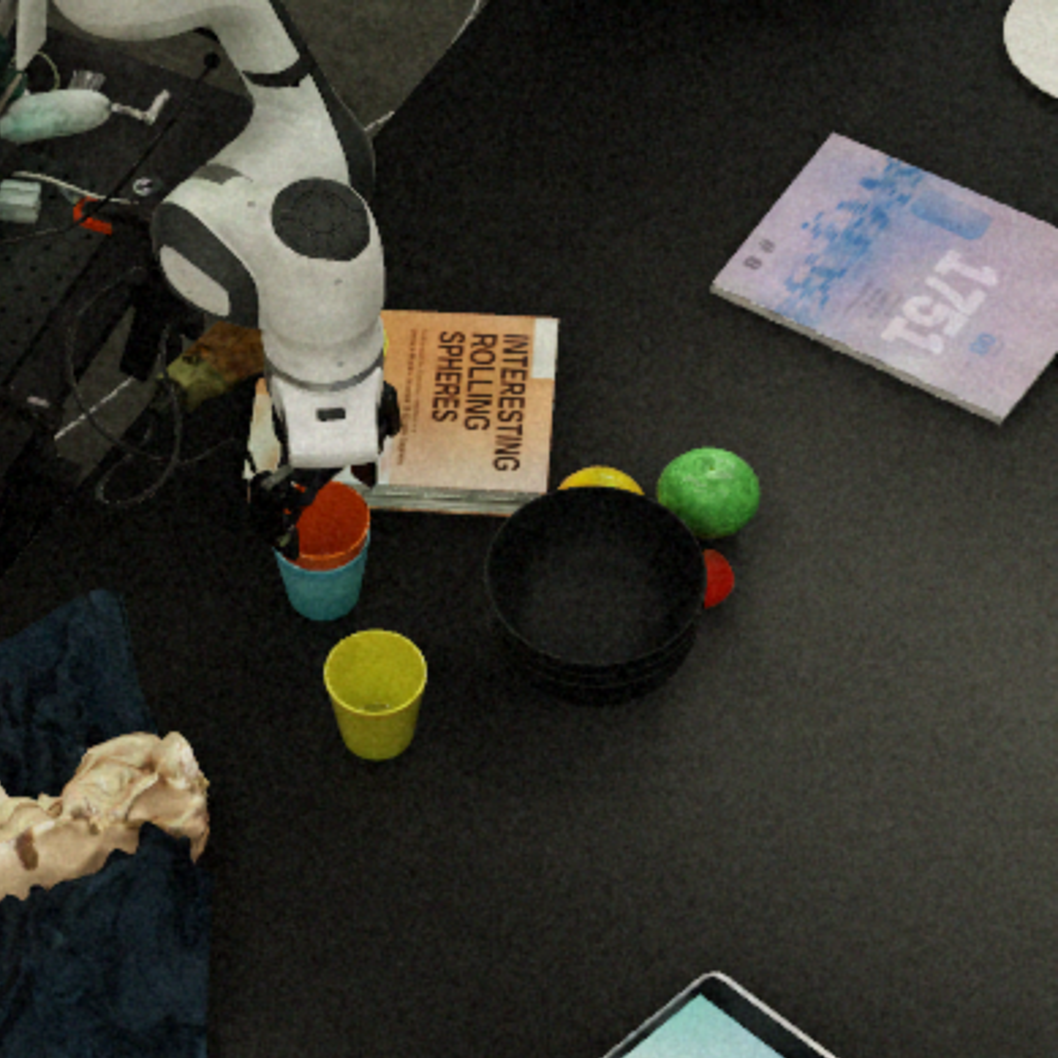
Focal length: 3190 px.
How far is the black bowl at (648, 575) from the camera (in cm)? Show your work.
Physical size ≈ 17.0 cm
Edge pixels: (484, 579), (707, 579)
Size in the image = 707 - 484 = 223 px
Depth = focal length × physical size / size in the image = 3190 × 17.0 / 223 = 243.2 cm
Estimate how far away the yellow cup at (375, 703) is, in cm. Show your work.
Physical size ≈ 9.9 cm
Edge pixels: (375, 630), (375, 758)
Size in the image = 758 - 630 = 128 px
Depth = focal length × physical size / size in the image = 3190 × 9.9 / 128 = 246.7 cm
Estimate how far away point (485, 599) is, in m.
2.452
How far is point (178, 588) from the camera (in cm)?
257.9
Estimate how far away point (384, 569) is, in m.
2.576
